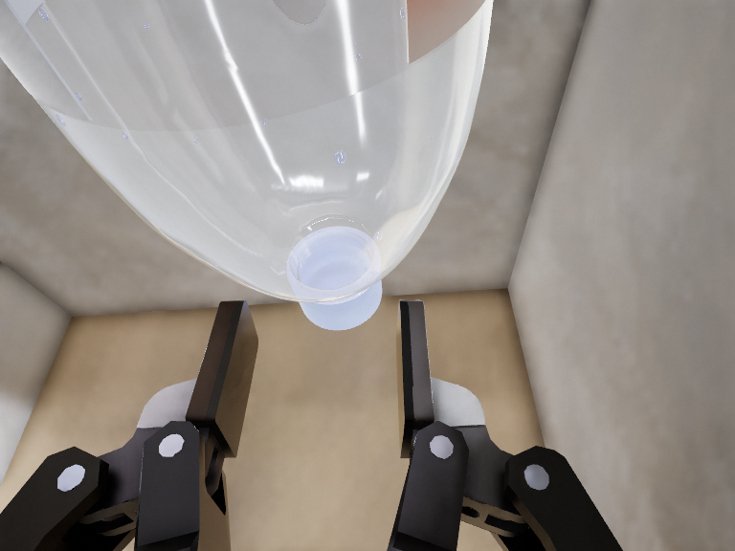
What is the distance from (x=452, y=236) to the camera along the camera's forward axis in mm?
195

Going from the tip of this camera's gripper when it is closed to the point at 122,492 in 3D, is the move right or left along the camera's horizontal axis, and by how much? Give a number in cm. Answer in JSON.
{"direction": "left", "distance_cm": 3.8}

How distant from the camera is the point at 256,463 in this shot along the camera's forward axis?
192 mm

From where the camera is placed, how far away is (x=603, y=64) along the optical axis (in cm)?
11.2

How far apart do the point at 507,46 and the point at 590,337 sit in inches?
3.45

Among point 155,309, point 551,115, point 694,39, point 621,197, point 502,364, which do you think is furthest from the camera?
point 155,309

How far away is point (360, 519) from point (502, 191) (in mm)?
141

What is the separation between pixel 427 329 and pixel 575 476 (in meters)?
0.133

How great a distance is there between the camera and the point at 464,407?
10.5 cm

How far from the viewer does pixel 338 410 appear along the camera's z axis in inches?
7.92

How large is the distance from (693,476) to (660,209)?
0.054m

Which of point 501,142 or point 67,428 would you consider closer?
point 501,142

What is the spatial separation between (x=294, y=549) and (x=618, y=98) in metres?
0.185

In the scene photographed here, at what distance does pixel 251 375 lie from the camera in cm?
13.1

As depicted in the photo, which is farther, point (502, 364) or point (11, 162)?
point (502, 364)

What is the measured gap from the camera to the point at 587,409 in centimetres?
13.8

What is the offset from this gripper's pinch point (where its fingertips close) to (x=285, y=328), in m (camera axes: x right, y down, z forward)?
(-0.029, 0.015, 0.093)

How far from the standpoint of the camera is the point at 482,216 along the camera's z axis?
0.184 meters

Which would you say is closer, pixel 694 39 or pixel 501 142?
pixel 694 39

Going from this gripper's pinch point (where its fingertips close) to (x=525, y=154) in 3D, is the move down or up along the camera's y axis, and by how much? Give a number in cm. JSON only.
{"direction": "up", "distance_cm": 5.5}

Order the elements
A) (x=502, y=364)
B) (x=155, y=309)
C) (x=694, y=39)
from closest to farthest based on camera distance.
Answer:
(x=694, y=39) < (x=502, y=364) < (x=155, y=309)

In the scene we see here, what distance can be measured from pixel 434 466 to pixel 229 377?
0.177ft

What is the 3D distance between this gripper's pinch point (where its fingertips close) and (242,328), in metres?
0.025

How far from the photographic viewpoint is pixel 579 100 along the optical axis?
0.128 m

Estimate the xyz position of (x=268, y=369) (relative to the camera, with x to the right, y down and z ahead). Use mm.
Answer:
(-48, 46, 216)

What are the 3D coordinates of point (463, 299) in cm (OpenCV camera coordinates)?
(4.9, 1.3, 22.8)

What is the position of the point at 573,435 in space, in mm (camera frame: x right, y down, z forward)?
(70, 54, 151)
